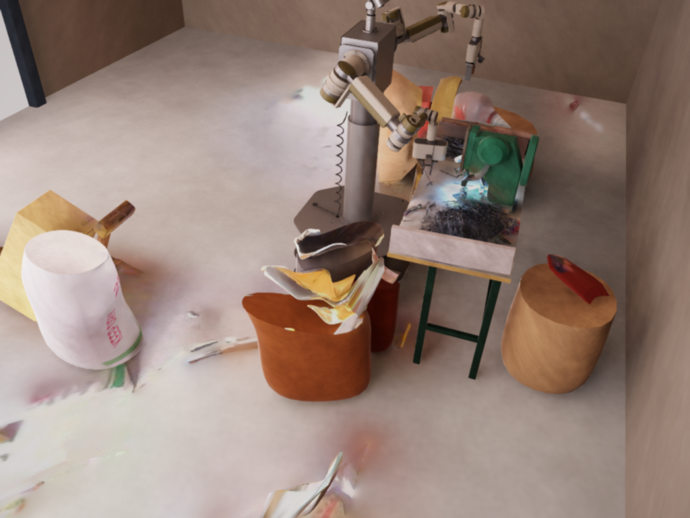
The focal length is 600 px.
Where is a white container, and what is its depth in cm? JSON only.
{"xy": [81, 283], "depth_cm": 243.7}
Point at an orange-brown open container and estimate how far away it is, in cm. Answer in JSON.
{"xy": [313, 347], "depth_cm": 243.7}
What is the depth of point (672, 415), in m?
2.113
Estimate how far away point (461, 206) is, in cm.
265.4
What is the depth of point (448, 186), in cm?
284.8
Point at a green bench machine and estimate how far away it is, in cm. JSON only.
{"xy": [494, 152], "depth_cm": 250.1}
